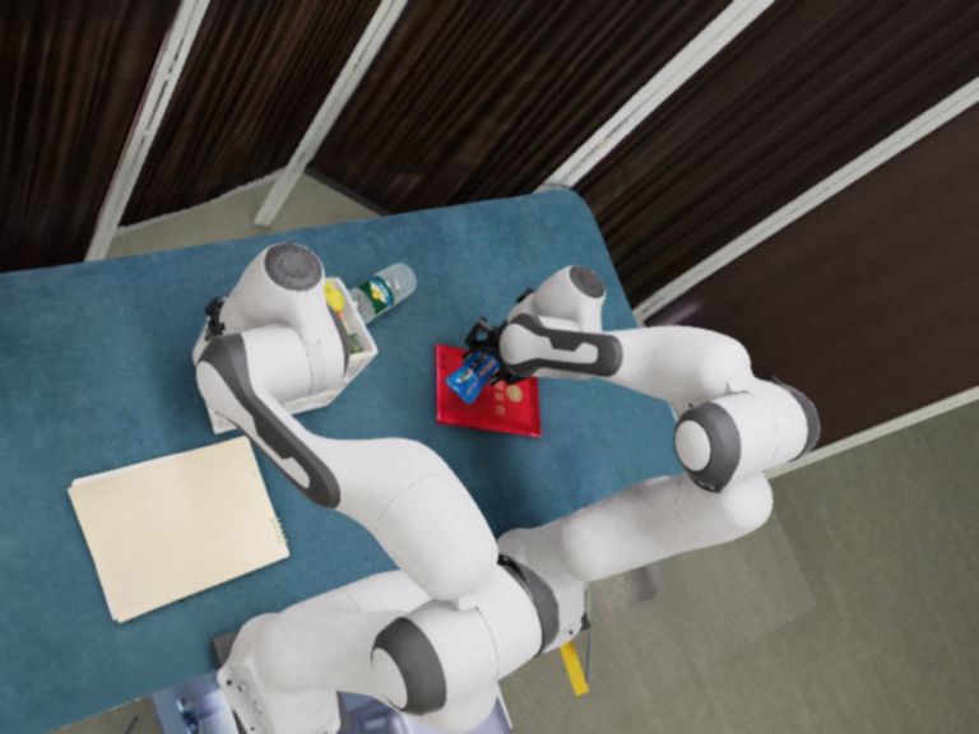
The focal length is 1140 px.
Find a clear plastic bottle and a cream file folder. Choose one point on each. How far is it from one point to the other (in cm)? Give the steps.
Clear plastic bottle: at (394, 289), depth ≈ 207.2 cm
Cream file folder: at (131, 515), depth ≈ 177.1 cm
Offset across the image ≈ 53.5 cm
Depth offset = 207.2 - 177.1 = 30.1 cm
Straight-line distance = sqrt(offset across the image^2 + depth offset^2) = sqrt(53.5^2 + 30.1^2) = 61.4 cm
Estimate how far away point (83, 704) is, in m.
1.656
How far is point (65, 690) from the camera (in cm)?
165.1
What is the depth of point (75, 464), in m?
1.766
